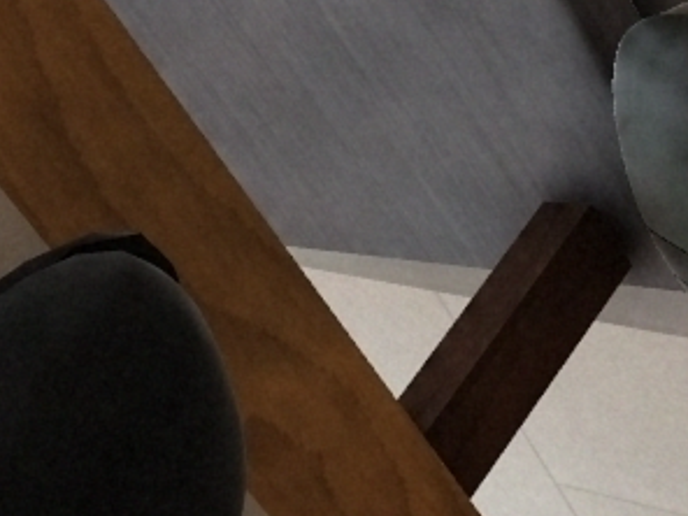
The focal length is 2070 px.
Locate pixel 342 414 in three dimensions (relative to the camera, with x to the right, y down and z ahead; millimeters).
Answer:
(0, 16, 205)

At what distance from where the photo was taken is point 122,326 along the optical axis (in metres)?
0.11

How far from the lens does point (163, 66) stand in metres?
0.30

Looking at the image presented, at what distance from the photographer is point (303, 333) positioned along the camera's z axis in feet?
0.66

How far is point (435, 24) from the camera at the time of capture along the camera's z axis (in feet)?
0.82

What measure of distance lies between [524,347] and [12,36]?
9.6 cm

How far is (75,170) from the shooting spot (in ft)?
0.60

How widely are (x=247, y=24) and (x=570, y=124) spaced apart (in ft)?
0.17

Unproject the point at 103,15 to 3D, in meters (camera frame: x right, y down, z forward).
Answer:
(-0.021, -0.021, 0.182)

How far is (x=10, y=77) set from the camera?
7.01 inches

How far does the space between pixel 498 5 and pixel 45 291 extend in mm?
134

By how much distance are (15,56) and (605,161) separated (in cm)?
9.5

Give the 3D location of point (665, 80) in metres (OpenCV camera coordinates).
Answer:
(0.034, -0.019, 0.216)

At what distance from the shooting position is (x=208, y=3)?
0.919 feet

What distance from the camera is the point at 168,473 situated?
0.11 m

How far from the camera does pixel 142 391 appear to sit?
11.1cm
